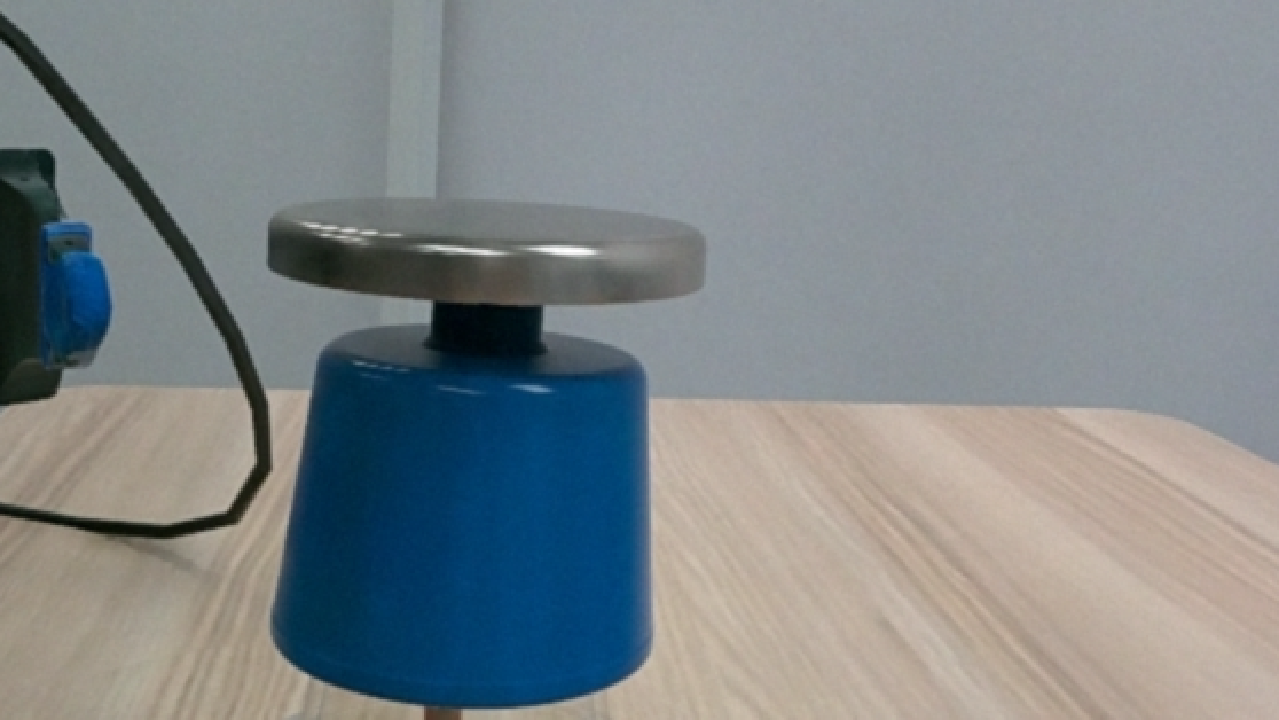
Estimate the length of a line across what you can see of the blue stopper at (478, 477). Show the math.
Real size: about 5.2 cm
Endpoints: (469, 708), (489, 199)
Apparent size = sqrt((489 - 469)^2 + (708 - 199)^2) = 509 px
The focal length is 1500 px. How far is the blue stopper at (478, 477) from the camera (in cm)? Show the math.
Depth = focal length * real size / apparent size = 1500 * 5.2 / 509 = 15.3 cm
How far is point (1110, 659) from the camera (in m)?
0.463
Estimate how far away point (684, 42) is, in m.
1.336
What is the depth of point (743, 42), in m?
1.291
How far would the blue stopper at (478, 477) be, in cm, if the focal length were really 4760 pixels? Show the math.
Depth = focal length * real size / apparent size = 4760 * 5.2 / 509 = 48.6 cm
